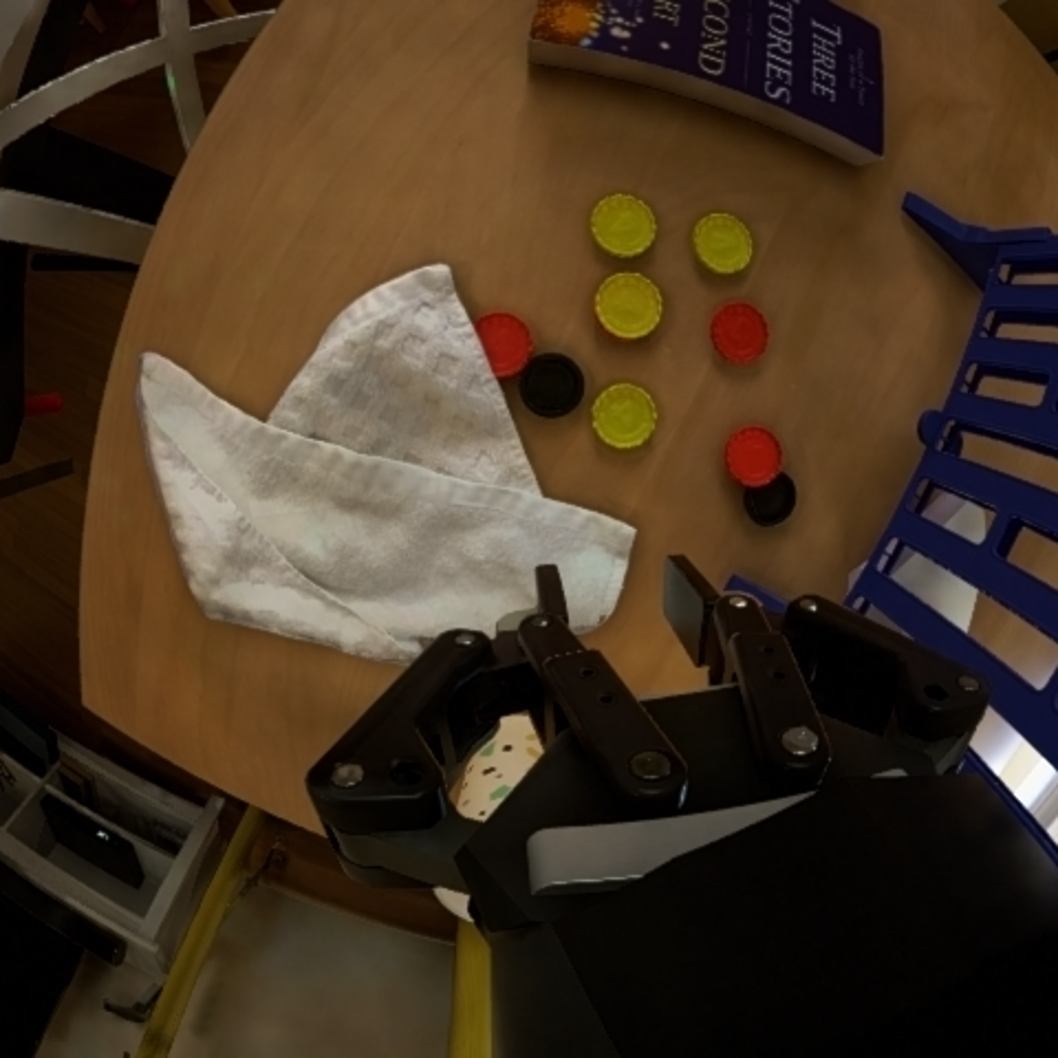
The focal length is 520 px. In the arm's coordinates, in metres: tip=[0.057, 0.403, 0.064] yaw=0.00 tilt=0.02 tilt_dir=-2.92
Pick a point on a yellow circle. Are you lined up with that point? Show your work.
Yellow circle: at (620, 303)
Spot straight below the gripper: (576, 502)
Offset right in the picture ≈ 0.024 m
Offset up in the picture ≈ 0.098 m
Picture right, in the arm's axes = (cos(yaw), sin(yaw)) = (cos(0.00), sin(0.00)) = (1.000, 0.000)
Picture up, in the arm's axes = (-sin(yaw), cos(yaw)) = (0.000, 1.000)
Move = offset right × picture right + offset up × picture up = 0.024 × (1.000, 0.000) + 0.098 × (0.000, 1.000) = (0.024, 0.098) m
Goal = tip + move = (0.057, 0.403) + (0.024, 0.098) = (0.081, 0.501) m
Length of the move = √(0.024² + 0.098²) = 0.101 m
Lined up (within 0.02 m)? 0.101 ≥ 0.02, so no
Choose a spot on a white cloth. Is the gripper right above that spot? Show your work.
White cloth: at (325, 503)
Spot straight below the gripper: (576, 502)
Offset right in the picture ≈ -0.130 m
Offset up in the picture ≈ 0.010 m
Picture right, in the arm's axes = (cos(yaw), sin(yaw)) = (cos(0.00), sin(0.00)) = (1.000, 0.000)
Picture up, in the arm's axes = (-sin(yaw), cos(yaw)) = (0.000, 1.000)
Move = offset right × picture right + offset up × picture up = -0.130 × (1.000, 0.000) + 0.010 × (0.000, 1.000) = (-0.130, 0.010) m
Goal = tip + move = (0.057, 0.403) + (-0.130, 0.010) = (-0.073, 0.413) m
Length of the move = √((-0.130)² + 0.010²) = 0.130 m
Lined up (within 0.02 m)? 0.130 ≥ 0.02, so no
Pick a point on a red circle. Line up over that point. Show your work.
Red circle: at (499, 331)
Spot straight below the gripper: (576, 502)
Offset right in the picture ≈ -0.034 m
Offset up in the picture ≈ 0.087 m
Picture right, in the arm's axes = (cos(yaw), sin(yaw)) = (cos(0.00), sin(0.00)) = (1.000, 0.000)
Picture up, in the arm's axes = (-sin(yaw), cos(yaw)) = (0.000, 1.000)
Move = offset right × picture right + offset up × picture up = -0.034 × (1.000, 0.000) + 0.087 × (0.000, 1.000) = (-0.034, 0.087) m
Goal = tip + move = (0.057, 0.403) + (-0.034, 0.087) = (0.023, 0.490) m
Length of the move = √((-0.034)² + 0.087²) = 0.093 m
Lined up already (within 0.02 m)? 0.093 ≥ 0.02, so no
